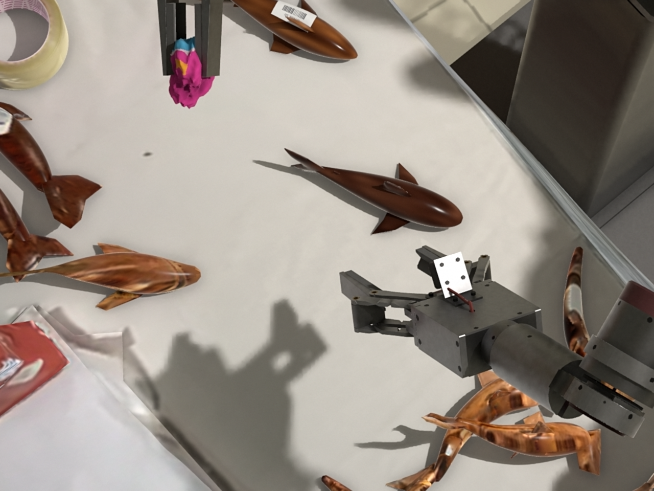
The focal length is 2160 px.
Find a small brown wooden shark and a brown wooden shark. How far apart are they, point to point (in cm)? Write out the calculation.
Small brown wooden shark: pixel (106, 267), depth: about 214.2 cm
Brown wooden shark: pixel (302, 22), depth: about 221.4 cm
Gap in the image plane: about 31.7 cm
Depth gap = 221.4 - 214.2 = 7.2 cm
Straight-line distance = sqrt(gap in the image plane^2 + depth gap^2) = sqrt(31.7^2 + 7.2^2) = 32.5 cm
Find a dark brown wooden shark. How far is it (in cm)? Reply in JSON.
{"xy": [404, 195], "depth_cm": 216.1}
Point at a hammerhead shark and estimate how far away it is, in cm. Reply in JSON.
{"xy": [565, 442], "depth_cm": 209.2}
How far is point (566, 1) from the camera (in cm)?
233.0
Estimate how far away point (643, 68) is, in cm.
232.0
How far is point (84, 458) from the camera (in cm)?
212.0
